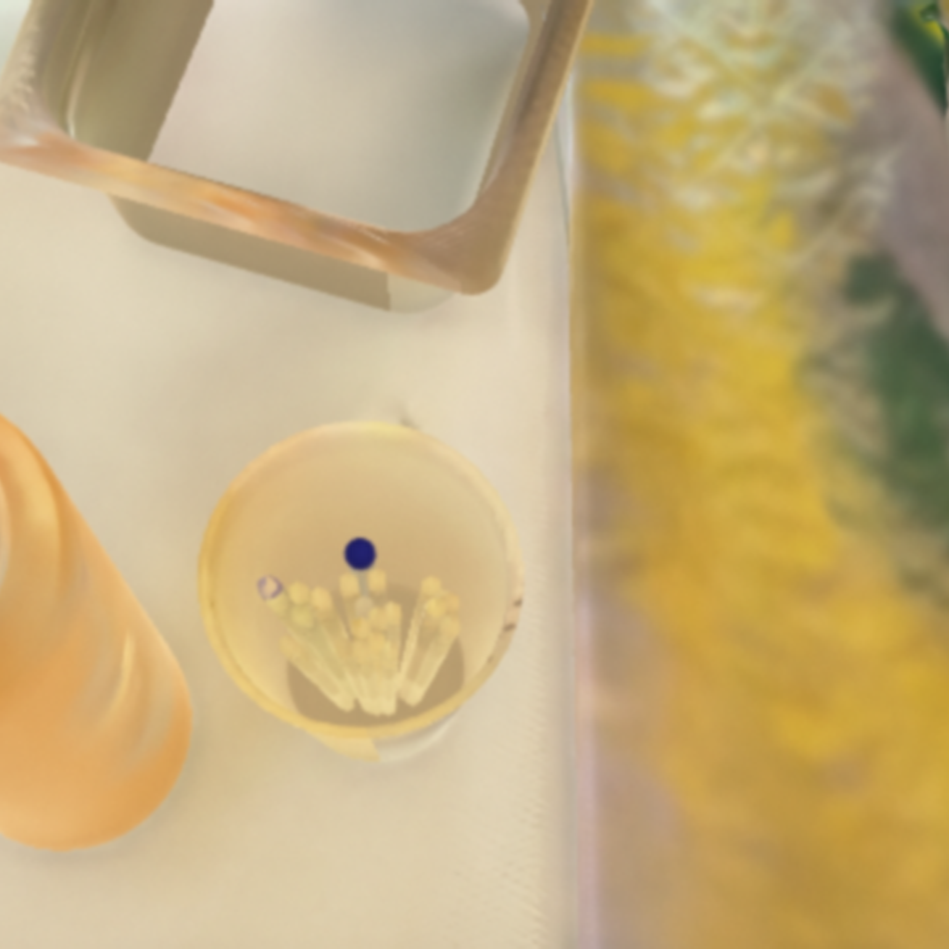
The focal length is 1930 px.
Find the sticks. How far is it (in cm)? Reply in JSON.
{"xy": [378, 652], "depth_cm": 52.6}
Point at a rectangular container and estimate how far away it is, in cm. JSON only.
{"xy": [61, 67], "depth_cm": 65.6}
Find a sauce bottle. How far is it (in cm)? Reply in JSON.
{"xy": [61, 760], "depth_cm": 52.2}
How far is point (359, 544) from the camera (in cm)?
52.7
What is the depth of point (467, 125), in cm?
72.7
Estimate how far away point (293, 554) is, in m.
0.616
